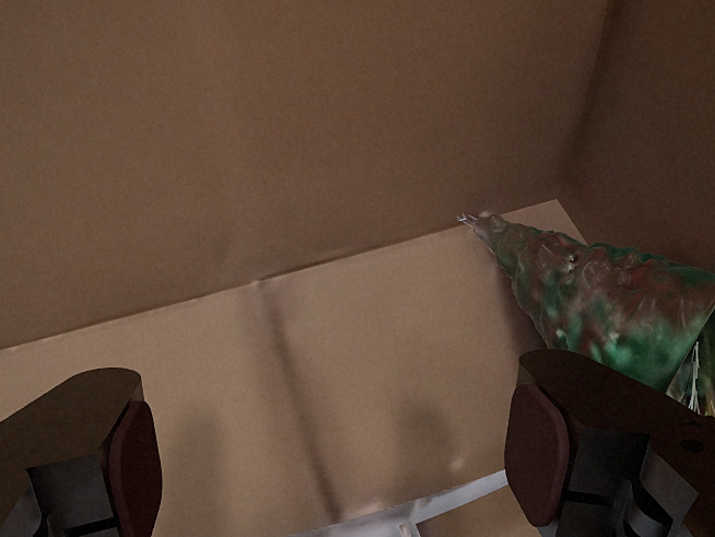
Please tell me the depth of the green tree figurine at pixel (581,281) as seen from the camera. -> 22.7 cm
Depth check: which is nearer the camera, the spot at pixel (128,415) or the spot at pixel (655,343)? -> The spot at pixel (128,415)
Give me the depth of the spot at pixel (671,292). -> 18.9 cm
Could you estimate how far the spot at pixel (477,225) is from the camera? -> 31.8 cm
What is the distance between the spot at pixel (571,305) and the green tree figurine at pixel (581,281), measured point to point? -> 1.4 cm
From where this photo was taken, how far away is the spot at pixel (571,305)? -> 23.2 cm
